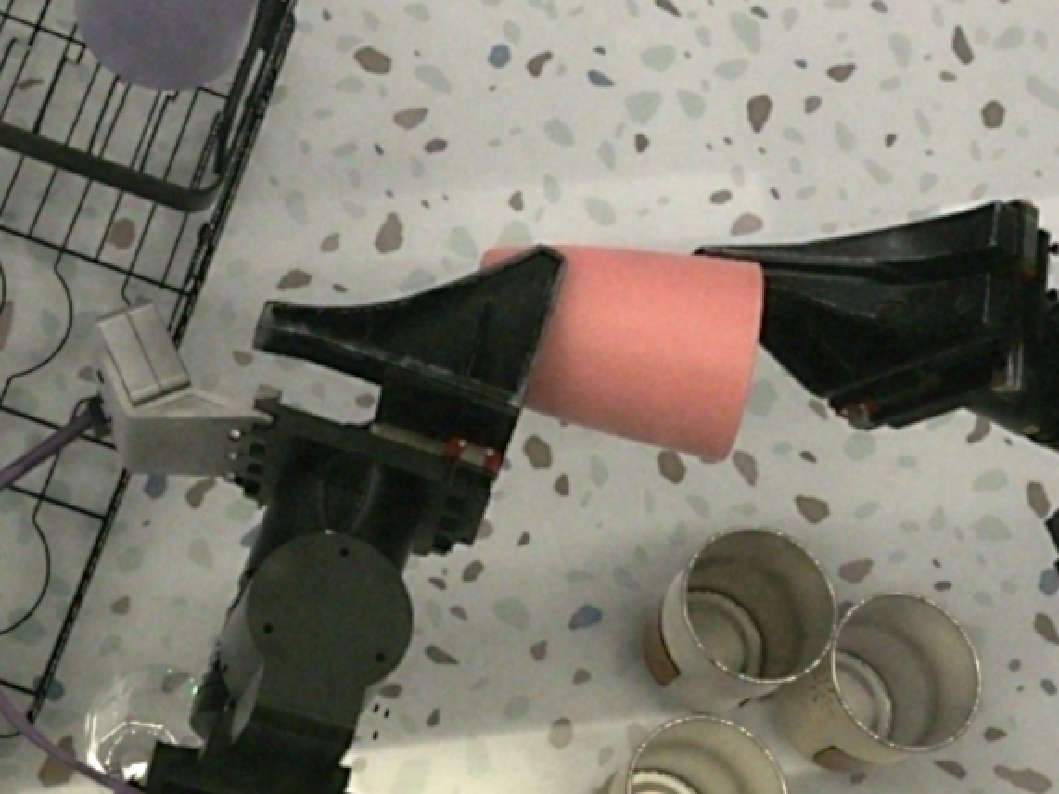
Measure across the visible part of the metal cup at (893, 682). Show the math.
True size ~ 10.3 cm
Edge pixels: (813, 764), (957, 619)
Size in the image = sqrt((957 - 813)**2 + (764 - 619)**2) = 204 px
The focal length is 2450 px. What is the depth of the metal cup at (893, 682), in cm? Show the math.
Distance from the camera = focal length * true size / size in the image = 2450 * 10.3 / 204 = 123.7 cm
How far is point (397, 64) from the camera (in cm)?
132.5
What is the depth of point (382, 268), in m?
1.278
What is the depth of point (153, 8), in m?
1.004
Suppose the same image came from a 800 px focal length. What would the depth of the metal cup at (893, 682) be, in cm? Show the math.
Distance from the camera = focal length * true size / size in the image = 800 * 10.3 / 204 = 40.4 cm
